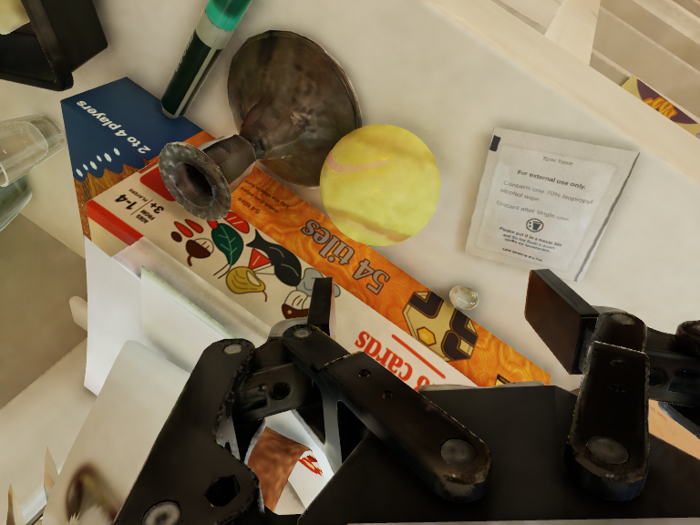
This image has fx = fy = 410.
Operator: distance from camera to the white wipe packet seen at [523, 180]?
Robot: 8.3 in from the camera.
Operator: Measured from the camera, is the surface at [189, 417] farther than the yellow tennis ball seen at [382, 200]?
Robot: no
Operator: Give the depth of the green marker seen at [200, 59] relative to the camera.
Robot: Its depth is about 9.4 in.
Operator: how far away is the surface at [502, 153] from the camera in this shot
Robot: Estimated at 8.2 in.
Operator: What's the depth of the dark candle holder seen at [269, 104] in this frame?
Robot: Around 8.9 in.
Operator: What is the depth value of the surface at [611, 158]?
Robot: I'd estimate 7.4 in.
